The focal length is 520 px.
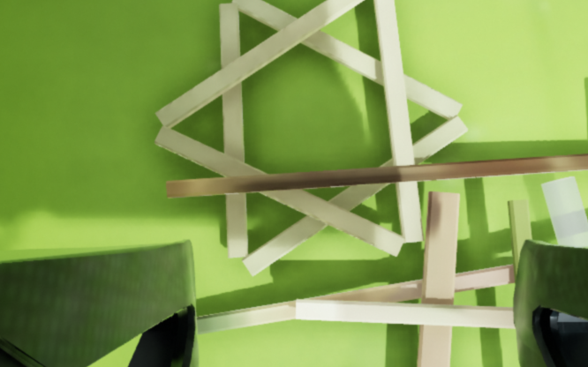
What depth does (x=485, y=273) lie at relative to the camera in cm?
11.8

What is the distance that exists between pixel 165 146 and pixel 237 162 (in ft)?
0.058

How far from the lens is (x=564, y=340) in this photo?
73mm

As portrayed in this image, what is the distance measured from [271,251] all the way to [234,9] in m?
0.062

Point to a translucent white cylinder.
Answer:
(567, 226)

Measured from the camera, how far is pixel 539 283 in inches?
2.92

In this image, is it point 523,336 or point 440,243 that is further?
point 440,243

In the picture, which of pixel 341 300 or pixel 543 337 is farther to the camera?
pixel 341 300

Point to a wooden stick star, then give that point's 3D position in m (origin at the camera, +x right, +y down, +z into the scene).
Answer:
[441,106], at (0.036, -0.019, 0.129)

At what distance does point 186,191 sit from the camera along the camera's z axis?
0.386 ft

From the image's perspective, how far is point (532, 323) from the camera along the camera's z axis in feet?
0.247

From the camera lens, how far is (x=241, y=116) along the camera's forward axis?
0.425ft

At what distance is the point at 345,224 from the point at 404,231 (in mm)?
14

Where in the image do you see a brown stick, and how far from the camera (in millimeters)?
(280, 182), 119 millimeters

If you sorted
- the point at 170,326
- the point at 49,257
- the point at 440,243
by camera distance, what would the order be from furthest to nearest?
the point at 440,243
the point at 170,326
the point at 49,257

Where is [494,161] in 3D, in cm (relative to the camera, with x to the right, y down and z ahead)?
(4.7, -0.5, 12.4)

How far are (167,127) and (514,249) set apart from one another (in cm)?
8.4

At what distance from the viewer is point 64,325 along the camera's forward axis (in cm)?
3.7

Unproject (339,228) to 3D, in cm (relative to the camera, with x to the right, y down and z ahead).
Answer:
(1.0, 1.0, 12.0)

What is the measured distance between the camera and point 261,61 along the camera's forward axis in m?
0.128
